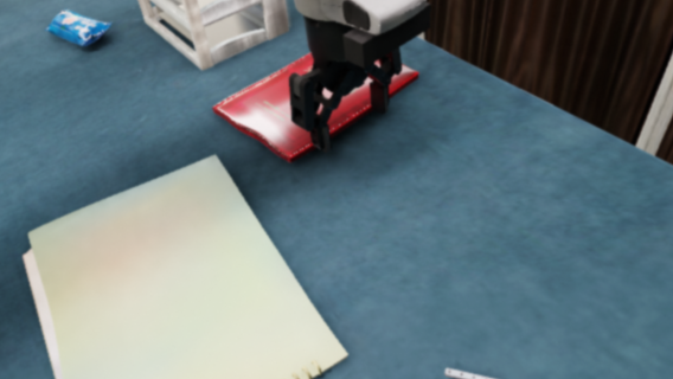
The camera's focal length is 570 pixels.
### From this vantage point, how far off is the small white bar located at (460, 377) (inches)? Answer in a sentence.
The distance between the lens and the small white bar located at (460, 377) is 17.4 in.

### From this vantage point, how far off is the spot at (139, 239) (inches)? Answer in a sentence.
The distance between the lens and the spot at (139, 239) is 22.6 in.

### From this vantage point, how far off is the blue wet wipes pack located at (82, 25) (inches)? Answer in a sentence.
The distance between the lens and the blue wet wipes pack located at (82, 25) is 35.1 in.

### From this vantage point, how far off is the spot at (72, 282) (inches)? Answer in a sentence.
The distance between the lens and the spot at (72, 282) is 21.5 in.

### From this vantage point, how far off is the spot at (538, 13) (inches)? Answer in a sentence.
The distance between the lens and the spot at (538, 13) is 39.8 in.

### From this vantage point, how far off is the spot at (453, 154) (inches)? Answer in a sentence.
The distance between the lens and the spot at (453, 154) is 24.8 in.

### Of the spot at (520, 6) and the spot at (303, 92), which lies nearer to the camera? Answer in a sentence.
From the camera's viewpoint, the closer of the spot at (520, 6) and the spot at (303, 92) is the spot at (303, 92).

